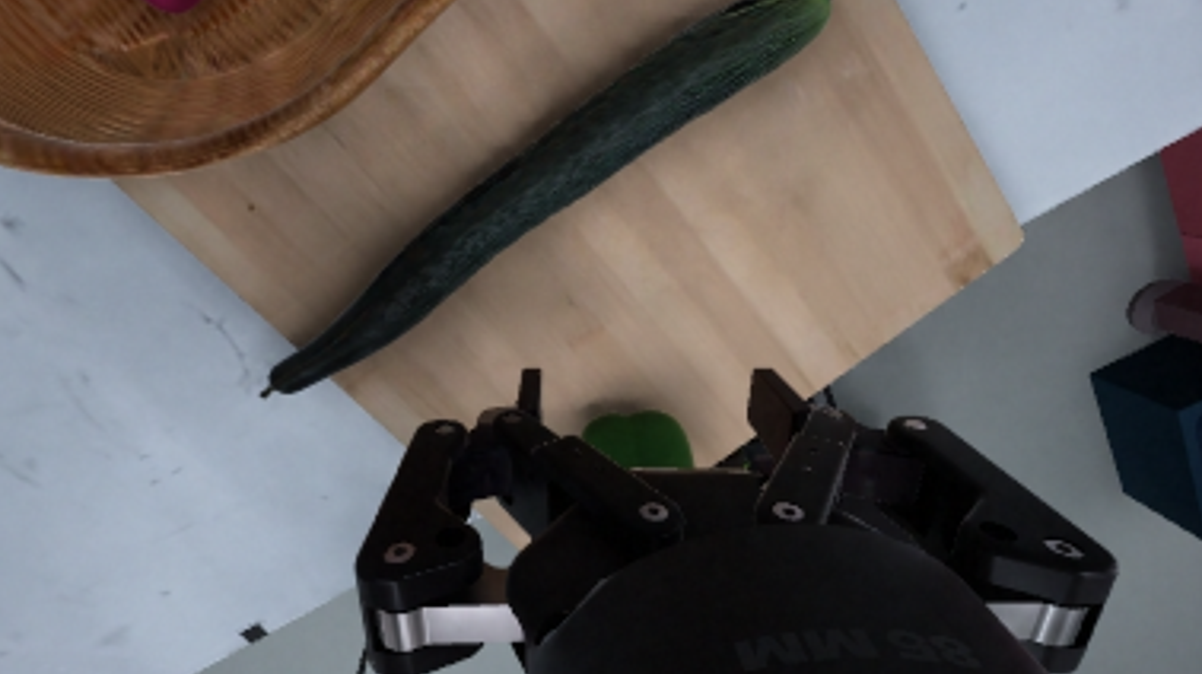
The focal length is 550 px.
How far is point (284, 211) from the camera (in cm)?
29.4
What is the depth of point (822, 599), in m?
0.064
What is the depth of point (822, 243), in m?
0.309
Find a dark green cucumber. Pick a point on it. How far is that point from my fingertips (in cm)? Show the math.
Where the fingertips would meet: pixel (645, 383), depth ≈ 21.1 cm
Dark green cucumber: pixel (777, 17), depth ≈ 24.1 cm
Ahead = object depth − fingertip depth = 24.1 − 21.1 = 3.0 cm
Right of the fingertips ≈ 6.3 cm
Down from the fingertips ≈ -15.7 cm
Straight-line distance = √(ahead² + right² + down²) = √(3.0² + 6.3² + (-15.7)²) = 17.2 cm
